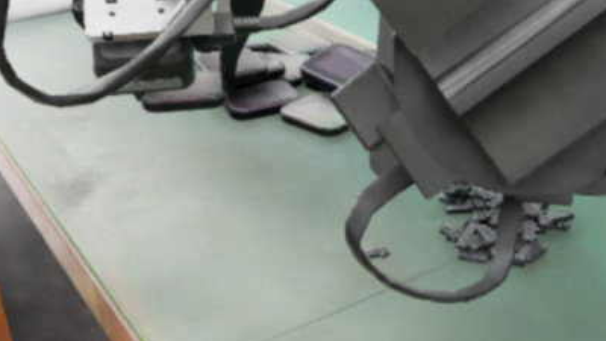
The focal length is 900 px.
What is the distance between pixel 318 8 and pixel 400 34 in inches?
9.31

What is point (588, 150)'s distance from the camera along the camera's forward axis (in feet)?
0.597

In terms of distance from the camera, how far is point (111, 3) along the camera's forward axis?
37.1cm

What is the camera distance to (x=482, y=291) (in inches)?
9.83

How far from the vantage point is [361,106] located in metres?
0.196

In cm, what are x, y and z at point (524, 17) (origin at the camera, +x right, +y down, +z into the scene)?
(4.5, -3.1, 18.0)

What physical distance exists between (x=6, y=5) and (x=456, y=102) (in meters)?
0.136

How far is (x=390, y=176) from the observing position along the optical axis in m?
0.222

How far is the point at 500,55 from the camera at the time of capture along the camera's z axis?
17.9cm

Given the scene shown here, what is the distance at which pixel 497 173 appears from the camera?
0.187m

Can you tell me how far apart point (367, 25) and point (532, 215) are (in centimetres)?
30.7

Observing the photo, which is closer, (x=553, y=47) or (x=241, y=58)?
(x=553, y=47)

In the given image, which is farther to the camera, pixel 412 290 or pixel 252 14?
pixel 252 14

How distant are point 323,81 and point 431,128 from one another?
345 millimetres

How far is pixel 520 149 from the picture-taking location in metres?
0.182

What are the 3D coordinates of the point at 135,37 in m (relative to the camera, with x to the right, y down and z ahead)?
(-0.068, -0.054, 0.368)

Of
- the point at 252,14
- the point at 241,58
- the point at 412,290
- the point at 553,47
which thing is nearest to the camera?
the point at 553,47
